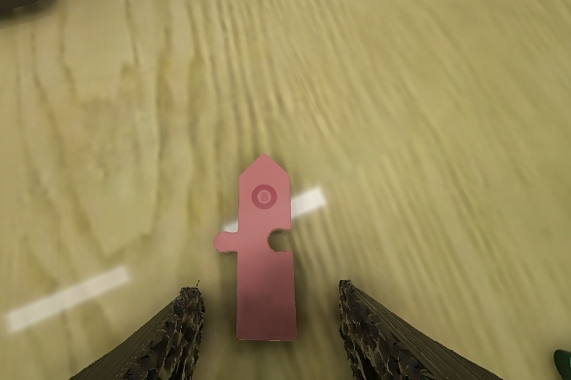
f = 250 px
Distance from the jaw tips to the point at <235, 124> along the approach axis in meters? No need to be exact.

0.05 metres

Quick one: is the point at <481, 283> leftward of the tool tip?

No

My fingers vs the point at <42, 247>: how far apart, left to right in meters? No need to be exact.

Left: 0.09 metres

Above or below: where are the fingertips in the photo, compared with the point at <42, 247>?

Below

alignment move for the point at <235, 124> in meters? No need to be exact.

Left: 0.01 metres, up: 0.06 metres

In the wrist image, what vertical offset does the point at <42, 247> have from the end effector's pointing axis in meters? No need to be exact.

Up: 0.01 metres

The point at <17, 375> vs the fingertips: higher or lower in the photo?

Lower

